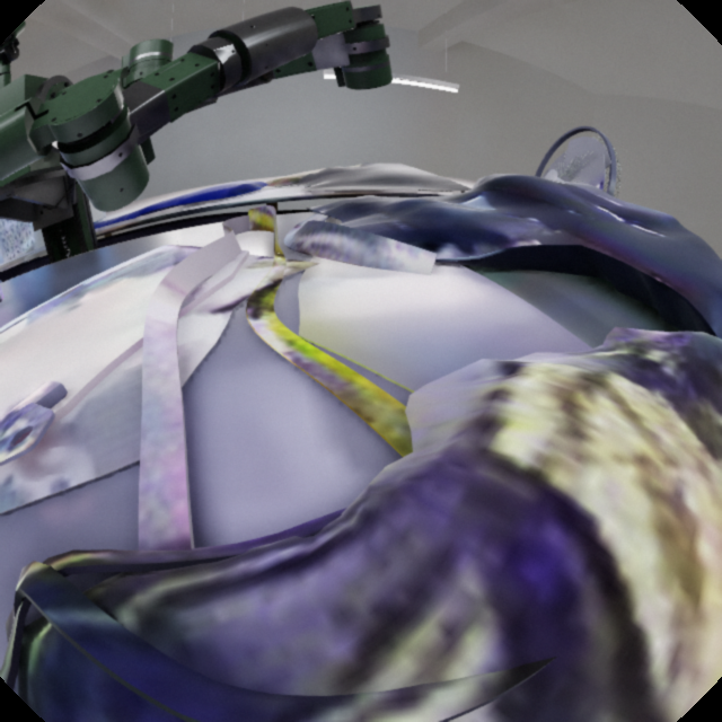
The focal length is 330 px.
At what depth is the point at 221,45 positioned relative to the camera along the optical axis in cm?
15.1

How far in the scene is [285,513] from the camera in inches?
3.30

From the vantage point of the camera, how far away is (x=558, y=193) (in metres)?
0.309

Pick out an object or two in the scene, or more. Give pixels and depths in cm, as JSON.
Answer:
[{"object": "long thin strip", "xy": [170, 510], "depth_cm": 7.3}, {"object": "grey cloth", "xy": [334, 176], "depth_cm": 153.3}, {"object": "fan", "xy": [569, 167], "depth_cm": 65.4}]

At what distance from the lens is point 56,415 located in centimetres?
9.9

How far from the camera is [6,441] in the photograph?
0.223 ft

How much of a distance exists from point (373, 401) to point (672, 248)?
0.315 m

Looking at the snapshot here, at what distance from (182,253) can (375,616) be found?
0.324 metres

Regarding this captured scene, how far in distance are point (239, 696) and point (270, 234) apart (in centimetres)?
37.4

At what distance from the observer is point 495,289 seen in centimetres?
21.3

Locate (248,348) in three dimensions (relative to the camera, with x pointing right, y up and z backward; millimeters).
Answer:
(-54, 6, -151)

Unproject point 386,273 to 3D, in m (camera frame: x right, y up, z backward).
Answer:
(0.018, 0.062, -0.229)

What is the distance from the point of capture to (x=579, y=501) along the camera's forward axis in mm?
54

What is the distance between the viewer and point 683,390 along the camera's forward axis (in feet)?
0.299

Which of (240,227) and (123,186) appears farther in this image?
(240,227)

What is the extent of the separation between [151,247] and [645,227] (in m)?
0.584

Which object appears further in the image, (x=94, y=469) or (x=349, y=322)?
(x=349, y=322)
